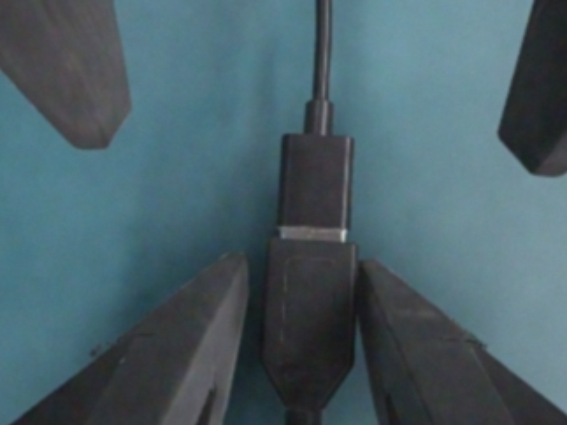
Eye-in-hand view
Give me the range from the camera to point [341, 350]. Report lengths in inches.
The depth is 3.8 in.
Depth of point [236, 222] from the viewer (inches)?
Roughly 4.8 in from the viewpoint.
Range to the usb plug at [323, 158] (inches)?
The usb plug at [323, 158] sits about 4.0 in away.
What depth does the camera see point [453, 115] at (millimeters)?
About 127 mm.
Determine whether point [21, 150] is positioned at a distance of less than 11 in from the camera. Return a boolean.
True
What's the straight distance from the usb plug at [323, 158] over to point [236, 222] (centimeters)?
It comes to 3.0 cm.
